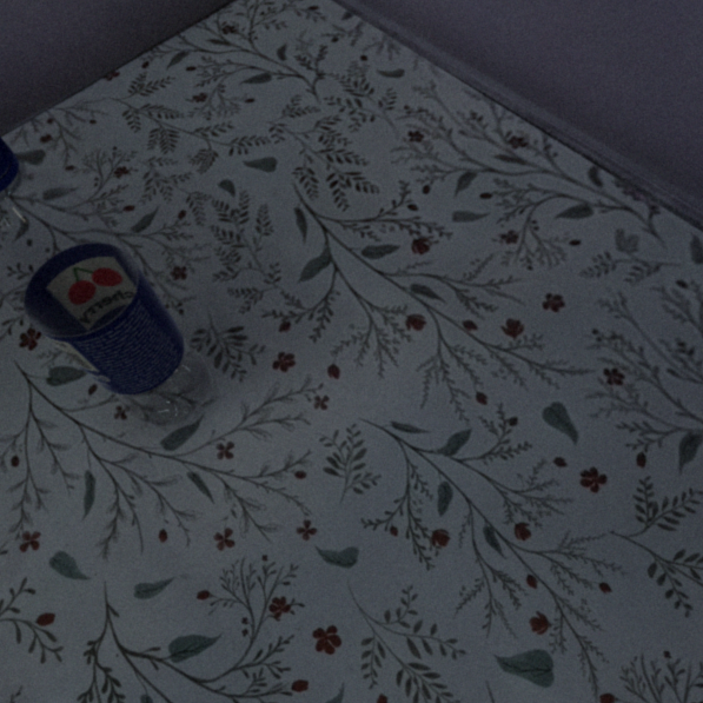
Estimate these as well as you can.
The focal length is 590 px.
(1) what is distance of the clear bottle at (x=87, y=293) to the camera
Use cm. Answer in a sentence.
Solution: The range from the camera to the clear bottle at (x=87, y=293) is 28.9 cm.
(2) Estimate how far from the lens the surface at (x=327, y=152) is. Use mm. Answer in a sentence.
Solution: The distance from the camera to the surface at (x=327, y=152) is 554 mm.
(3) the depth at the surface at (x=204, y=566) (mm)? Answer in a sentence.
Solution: The z-distance from the camera to the surface at (x=204, y=566) is 380 mm.
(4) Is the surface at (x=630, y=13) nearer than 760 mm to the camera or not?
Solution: Yes
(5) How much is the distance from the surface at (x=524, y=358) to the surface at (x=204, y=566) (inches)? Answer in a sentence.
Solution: The 3D distance between the surface at (x=524, y=358) and the surface at (x=204, y=566) comes to 10.5 in.
